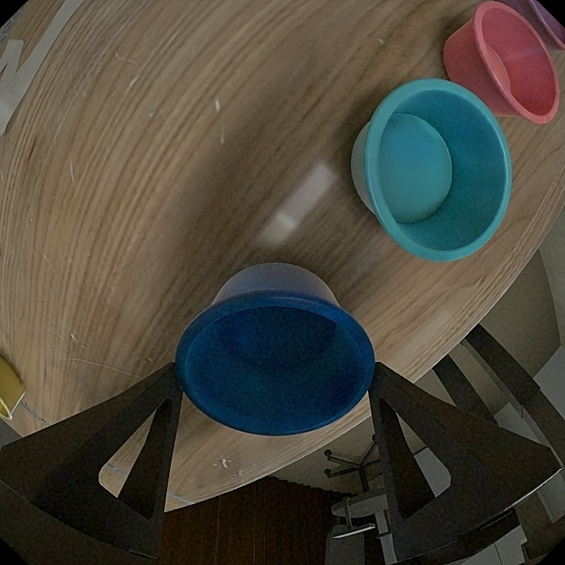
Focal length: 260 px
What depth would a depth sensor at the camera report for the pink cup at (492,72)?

about 0.060 meters

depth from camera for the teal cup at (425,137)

about 0.107 meters

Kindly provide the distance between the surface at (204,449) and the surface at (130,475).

about 0.181 meters

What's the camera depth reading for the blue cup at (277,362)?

about 0.146 meters

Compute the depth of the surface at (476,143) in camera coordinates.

about 0.086 meters

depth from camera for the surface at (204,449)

about 0.216 meters

